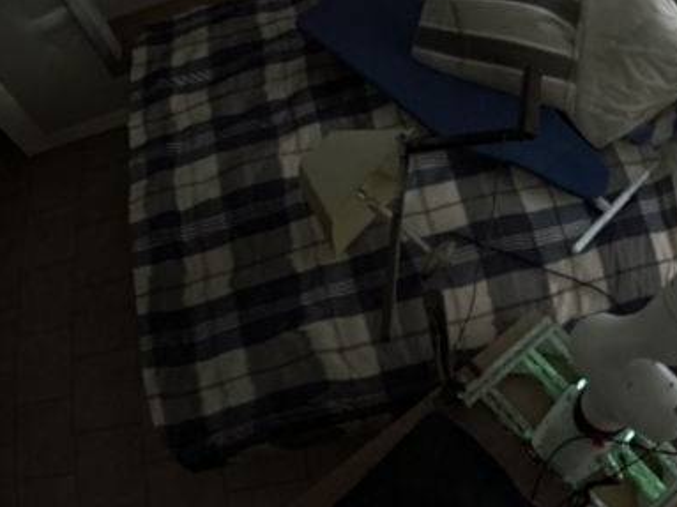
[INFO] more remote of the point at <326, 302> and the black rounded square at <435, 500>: The point at <326, 302>.
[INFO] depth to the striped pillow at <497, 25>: 1.63 meters.
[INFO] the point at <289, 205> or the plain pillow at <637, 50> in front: The plain pillow at <637, 50>.
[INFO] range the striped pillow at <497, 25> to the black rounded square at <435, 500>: 1.19 meters.
